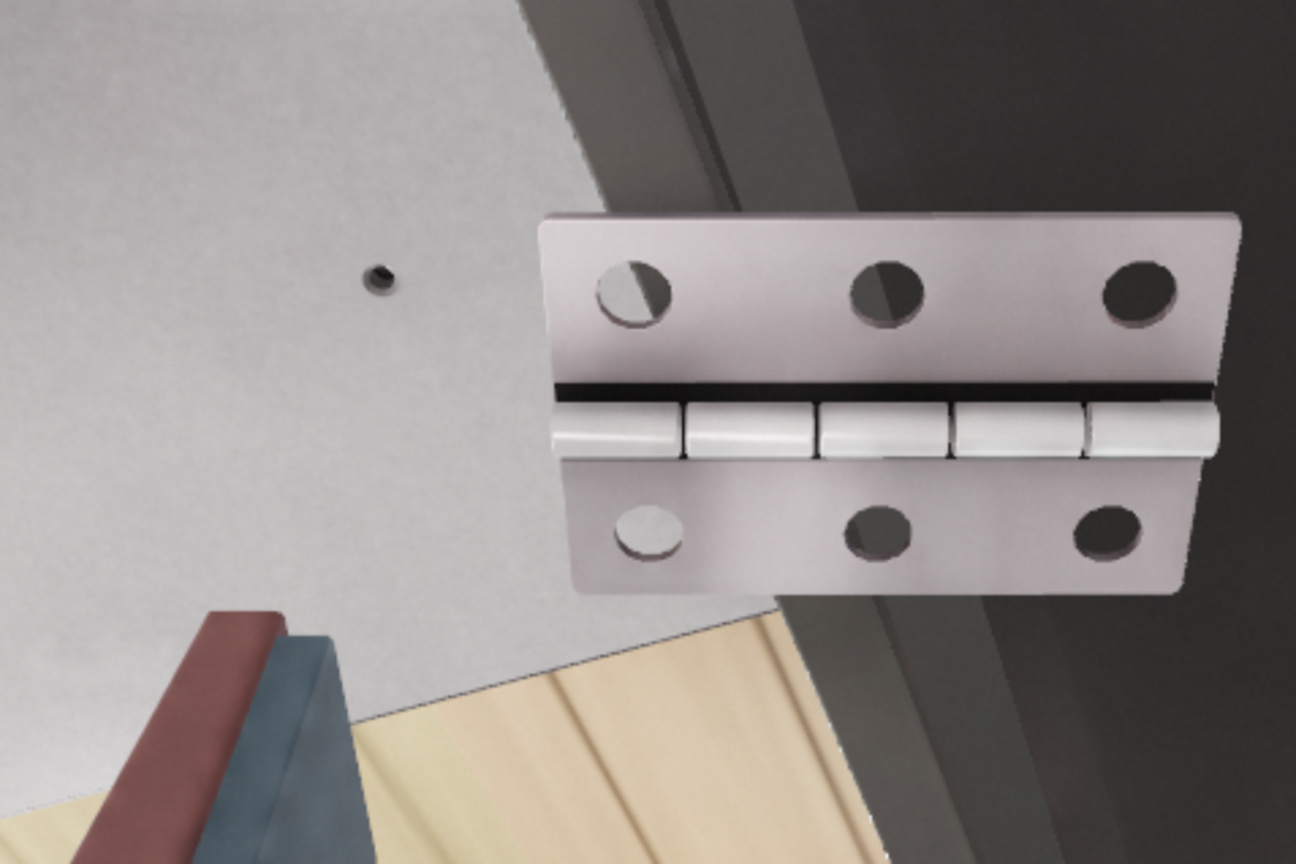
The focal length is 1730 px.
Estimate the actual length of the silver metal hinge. 5 cm.
